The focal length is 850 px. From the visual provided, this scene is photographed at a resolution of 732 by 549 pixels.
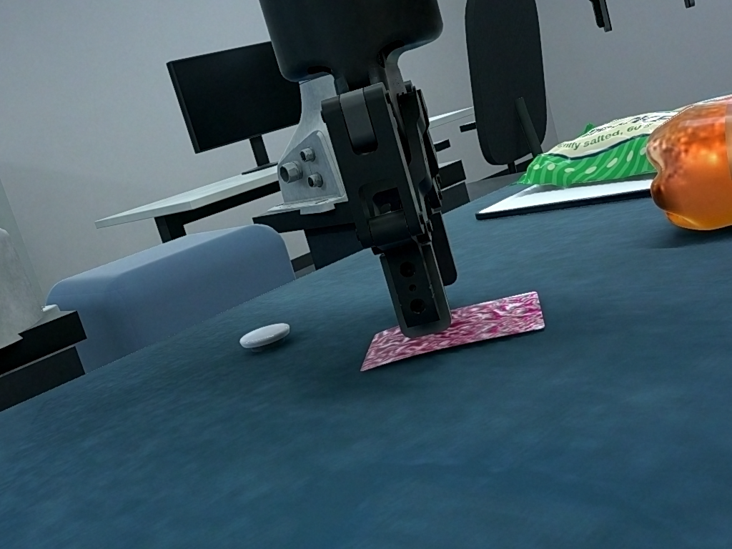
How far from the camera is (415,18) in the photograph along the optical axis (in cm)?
34.7

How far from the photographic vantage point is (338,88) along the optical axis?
13.60 inches

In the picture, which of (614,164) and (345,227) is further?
(345,227)

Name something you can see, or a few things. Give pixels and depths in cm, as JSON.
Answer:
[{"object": "green snack bag", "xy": [594, 156], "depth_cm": 65.5}, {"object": "white disc", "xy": [279, 331], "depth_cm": 46.8}, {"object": "pink marbled card", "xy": [465, 322], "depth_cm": 40.0}]

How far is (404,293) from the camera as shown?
34.7 centimetres

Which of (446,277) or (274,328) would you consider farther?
(274,328)

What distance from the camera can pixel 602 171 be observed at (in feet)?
2.132

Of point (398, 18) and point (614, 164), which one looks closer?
point (398, 18)

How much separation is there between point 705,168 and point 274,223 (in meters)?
0.657

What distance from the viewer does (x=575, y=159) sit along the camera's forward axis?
0.669 m

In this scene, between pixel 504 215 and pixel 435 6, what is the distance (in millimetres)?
321

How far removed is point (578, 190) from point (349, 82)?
1.170 ft

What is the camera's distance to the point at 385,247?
1.100 feet

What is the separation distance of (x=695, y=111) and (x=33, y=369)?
19.55 inches

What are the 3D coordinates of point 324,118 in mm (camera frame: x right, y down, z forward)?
(-16, -59, 318)

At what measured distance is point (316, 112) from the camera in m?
0.941

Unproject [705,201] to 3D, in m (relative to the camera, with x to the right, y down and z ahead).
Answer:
(0.170, -0.036, 0.425)

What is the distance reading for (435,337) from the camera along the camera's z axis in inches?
15.38
